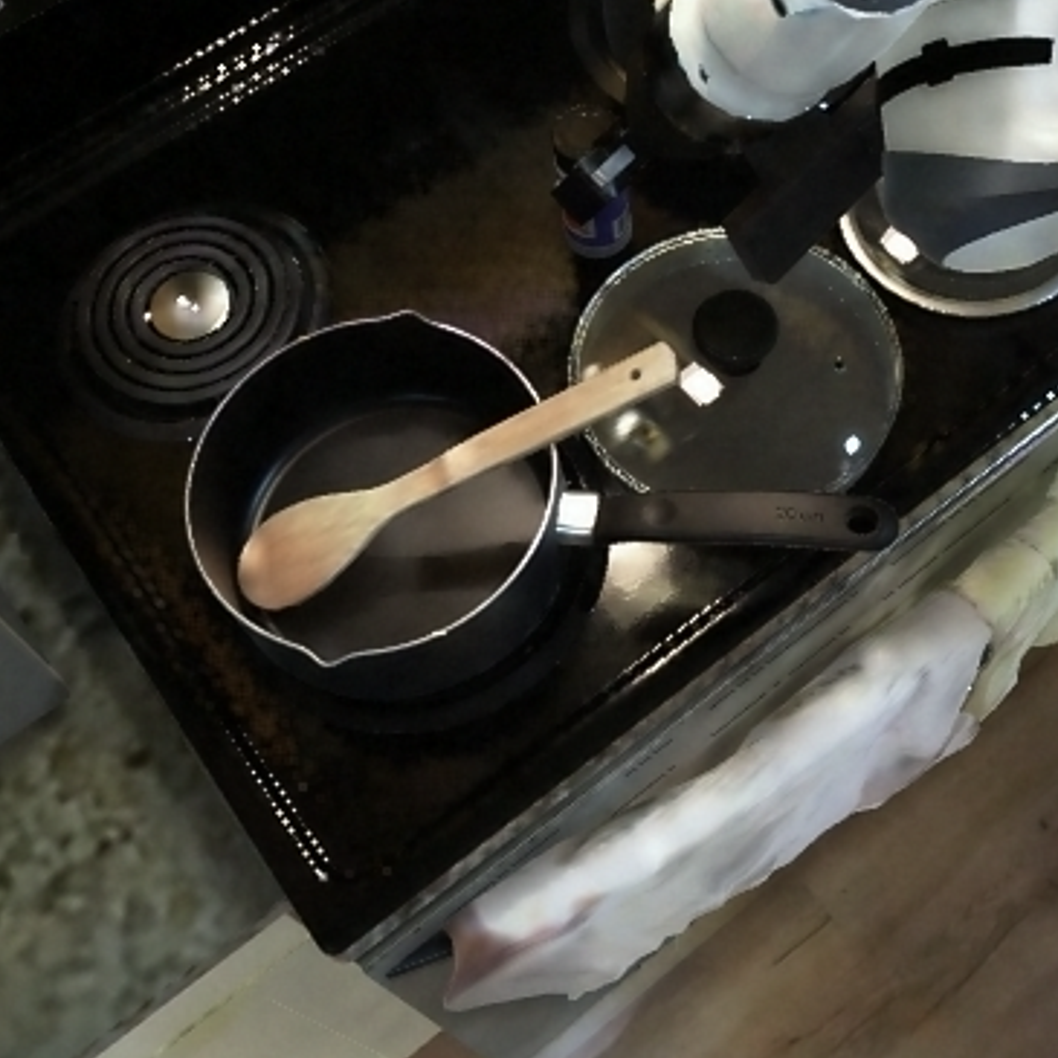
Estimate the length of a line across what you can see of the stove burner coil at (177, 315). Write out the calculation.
Actual span ≈ 14.8 cm
Opposite edges: (104, 382), (270, 231)
Span in pixels = √((270 − 104)² + (382 − 231)²) = 224 px
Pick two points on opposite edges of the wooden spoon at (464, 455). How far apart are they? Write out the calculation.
Actual span ≈ 29.1 cm
Opposite edges: (241, 586), (660, 342)
Span in pixels = √((660 − 241)² + (586 − 342)²) = 485 px
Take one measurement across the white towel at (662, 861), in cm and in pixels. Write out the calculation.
Actual span ≈ 39.7 cm
Opposite edges: (446, 1008), (991, 639)
Span in pixels = √((991 − 446)² + (1008 − 639)²) = 658 px
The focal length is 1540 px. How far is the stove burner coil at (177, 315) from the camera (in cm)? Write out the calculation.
Depth = focal length × actual span ÷ span in pixels = 1540 × 14.8 ÷ 224 = 101.8 cm
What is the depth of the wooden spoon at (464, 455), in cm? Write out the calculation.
Depth = focal length × actual span ÷ span in pixels = 1540 × 29.1 ÷ 485 = 92.4 cm
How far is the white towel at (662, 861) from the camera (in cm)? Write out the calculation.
Depth = focal length × actual span ÷ span in pixels = 1540 × 39.7 ÷ 658 = 92.9 cm
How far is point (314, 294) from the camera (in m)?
1.030
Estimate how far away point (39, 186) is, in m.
1.084
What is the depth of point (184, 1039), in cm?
103.7
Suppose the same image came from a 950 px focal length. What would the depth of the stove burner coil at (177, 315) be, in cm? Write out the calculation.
Depth = focal length × actual span ÷ span in pixels = 950 × 14.8 ÷ 224 = 62.8 cm
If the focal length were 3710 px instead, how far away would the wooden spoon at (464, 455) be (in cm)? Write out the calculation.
Depth = focal length × actual span ÷ span in pixels = 3710 × 29.1 ÷ 485 = 222.6 cm
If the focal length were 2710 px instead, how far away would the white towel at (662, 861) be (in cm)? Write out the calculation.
Depth = focal length × actual span ÷ span in pixels = 2710 × 39.7 ÷ 658 = 163.5 cm
